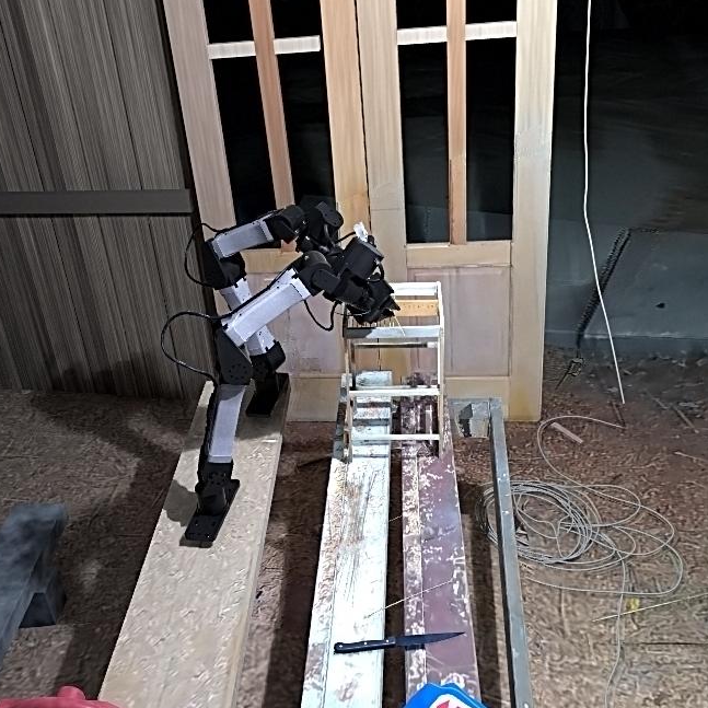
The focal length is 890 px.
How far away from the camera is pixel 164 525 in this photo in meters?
1.982

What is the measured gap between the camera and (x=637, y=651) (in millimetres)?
2313

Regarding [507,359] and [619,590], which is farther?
[507,359]

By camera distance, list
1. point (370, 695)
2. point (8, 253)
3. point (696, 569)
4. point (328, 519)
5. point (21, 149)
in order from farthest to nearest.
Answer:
point (8, 253) > point (21, 149) > point (696, 569) > point (328, 519) > point (370, 695)

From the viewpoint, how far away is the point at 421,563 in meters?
1.810

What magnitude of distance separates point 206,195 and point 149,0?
2.035 ft

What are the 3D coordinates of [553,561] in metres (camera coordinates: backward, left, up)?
(-2.554, -0.555, -0.583)

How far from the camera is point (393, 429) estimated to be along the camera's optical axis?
7.734 ft

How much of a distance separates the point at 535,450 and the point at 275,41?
61.75 inches

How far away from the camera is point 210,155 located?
2.852 metres

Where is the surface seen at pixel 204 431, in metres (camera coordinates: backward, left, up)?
(-2.284, 0.387, -0.200)

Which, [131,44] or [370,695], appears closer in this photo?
[370,695]

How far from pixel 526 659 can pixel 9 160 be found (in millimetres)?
2433

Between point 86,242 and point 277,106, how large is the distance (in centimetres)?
92.7

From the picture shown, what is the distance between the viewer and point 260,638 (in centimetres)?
220.2

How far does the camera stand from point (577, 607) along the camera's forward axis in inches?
95.67

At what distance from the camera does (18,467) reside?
124.60 inches

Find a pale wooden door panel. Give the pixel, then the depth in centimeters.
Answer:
(511, 366), 310.7 centimeters
